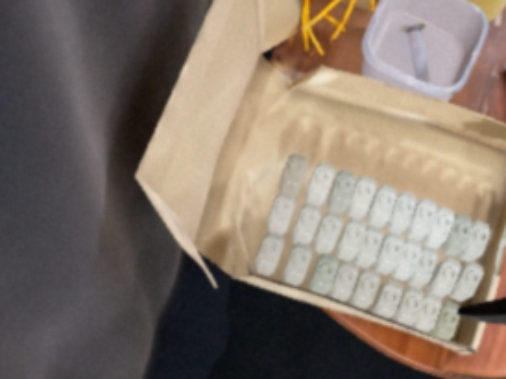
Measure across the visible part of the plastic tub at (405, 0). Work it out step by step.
Real size ≈ 10.1 cm
Edge pixels: (371, 17), (474, 64)
Size in pixels = √((474 - 371)² + (64 - 17)²) = 113 px
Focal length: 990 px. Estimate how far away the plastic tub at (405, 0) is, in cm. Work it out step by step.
Depth = focal length · real size / size in pixels = 990 · 10.1 / 113 = 88.5 cm
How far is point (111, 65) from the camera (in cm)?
64.2
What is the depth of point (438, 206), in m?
0.932
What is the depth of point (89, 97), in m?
0.587
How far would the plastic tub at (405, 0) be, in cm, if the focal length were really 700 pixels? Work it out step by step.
Depth = focal length · real size / size in pixels = 700 · 10.1 / 113 = 62.6 cm
